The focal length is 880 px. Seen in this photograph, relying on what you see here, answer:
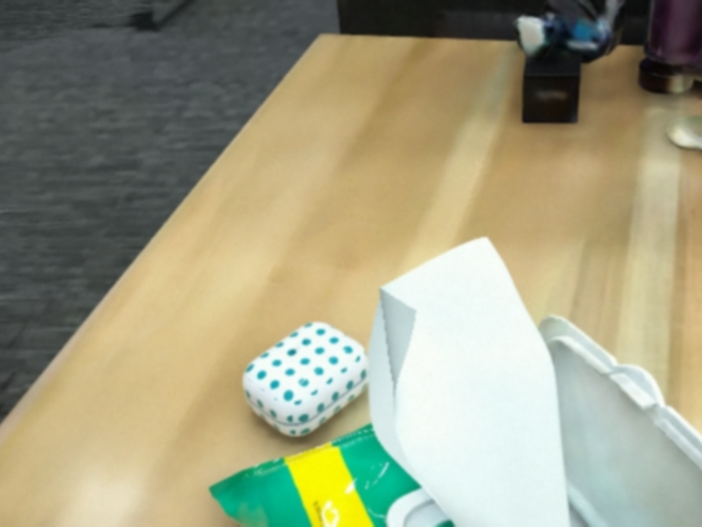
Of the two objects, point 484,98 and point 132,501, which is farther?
point 484,98

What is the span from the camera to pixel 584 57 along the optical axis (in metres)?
0.67

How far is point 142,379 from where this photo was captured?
19.21 inches

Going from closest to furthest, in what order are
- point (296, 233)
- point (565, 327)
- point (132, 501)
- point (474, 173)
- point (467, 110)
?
point (565, 327) < point (132, 501) < point (296, 233) < point (474, 173) < point (467, 110)

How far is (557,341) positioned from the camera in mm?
321

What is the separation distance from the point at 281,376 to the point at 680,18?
1.390ft

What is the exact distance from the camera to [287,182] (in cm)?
64.0

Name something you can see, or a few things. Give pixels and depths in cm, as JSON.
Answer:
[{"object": "polka-dot earbud case", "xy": [299, 398], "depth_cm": 42.5}]

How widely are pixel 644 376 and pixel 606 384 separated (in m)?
0.02

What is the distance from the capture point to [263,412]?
0.44m

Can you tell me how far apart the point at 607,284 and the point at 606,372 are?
23.4 cm

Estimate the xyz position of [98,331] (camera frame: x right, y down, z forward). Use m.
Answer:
(-0.152, 0.041, 0.525)

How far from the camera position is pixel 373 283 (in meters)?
0.54

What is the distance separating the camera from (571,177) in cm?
61.0

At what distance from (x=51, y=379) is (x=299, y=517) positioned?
8.29 inches

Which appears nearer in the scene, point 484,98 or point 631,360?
point 631,360

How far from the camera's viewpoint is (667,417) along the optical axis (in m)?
0.27

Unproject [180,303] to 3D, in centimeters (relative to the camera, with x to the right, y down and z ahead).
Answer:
(-10.5, 2.5, 53.9)
